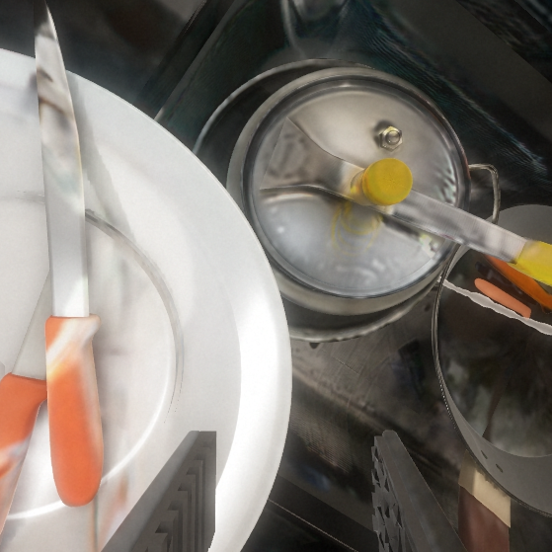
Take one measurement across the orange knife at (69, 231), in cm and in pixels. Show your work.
Actual size ≈ 17.5 cm
Endpoints: (63, 58), (79, 506)
Size in the image = √((79 − 63)² + (506 − 58)²) = 448 px
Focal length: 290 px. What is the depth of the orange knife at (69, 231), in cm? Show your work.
Distance = focal length × actual size ÷ size in the image = 290 × 17.5 ÷ 448 = 11.3 cm
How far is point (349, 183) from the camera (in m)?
0.17
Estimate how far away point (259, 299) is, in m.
0.11
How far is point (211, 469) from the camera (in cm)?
6.8
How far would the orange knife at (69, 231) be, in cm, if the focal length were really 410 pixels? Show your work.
Distance = focal length × actual size ÷ size in the image = 410 × 17.5 ÷ 448 = 16.0 cm
